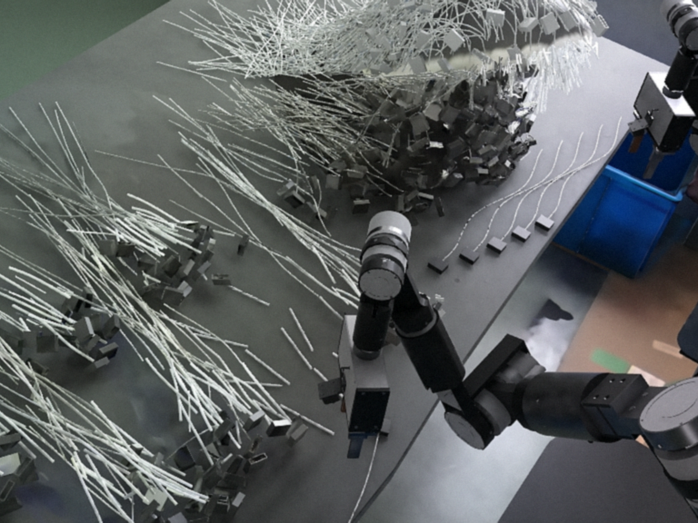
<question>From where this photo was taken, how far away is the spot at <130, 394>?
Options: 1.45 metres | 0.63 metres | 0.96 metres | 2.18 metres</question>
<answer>1.45 metres</answer>
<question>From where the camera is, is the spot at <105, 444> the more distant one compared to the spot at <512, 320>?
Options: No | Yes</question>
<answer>No</answer>
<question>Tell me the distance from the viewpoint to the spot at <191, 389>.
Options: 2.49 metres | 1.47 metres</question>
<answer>1.47 metres</answer>
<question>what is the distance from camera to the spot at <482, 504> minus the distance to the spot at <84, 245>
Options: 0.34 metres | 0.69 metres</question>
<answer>0.69 metres</answer>
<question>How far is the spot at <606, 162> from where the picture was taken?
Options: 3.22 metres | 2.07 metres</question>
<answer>2.07 metres</answer>
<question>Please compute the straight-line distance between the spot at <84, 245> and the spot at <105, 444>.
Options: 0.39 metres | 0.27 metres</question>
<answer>0.39 metres</answer>
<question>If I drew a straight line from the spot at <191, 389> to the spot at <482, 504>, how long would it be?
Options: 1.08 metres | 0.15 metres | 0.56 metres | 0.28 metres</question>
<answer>1.08 metres</answer>
